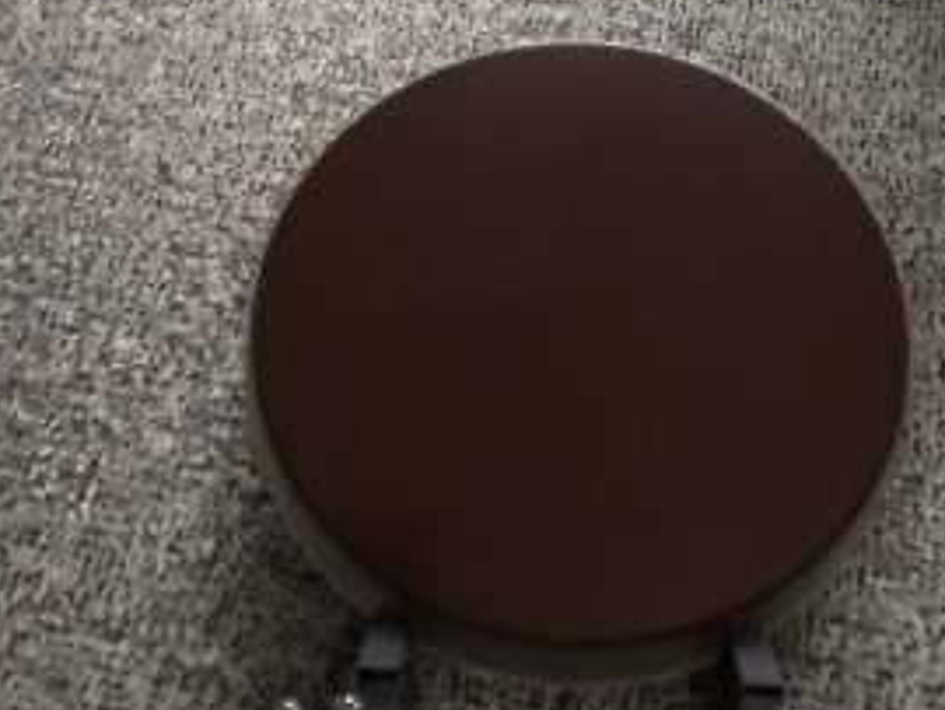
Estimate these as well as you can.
Operator: What depth would a depth sensor at the camera report for the dark brown disc?
A) 11.6 inches
B) 19.7 inches
C) 6.8 inches
Robot: C) 6.8 inches
Operator: Set the gripper width for the dark brown disc: how wide is it?
A) 8.9 inches
B) 5.5 inches
Robot: B) 5.5 inches
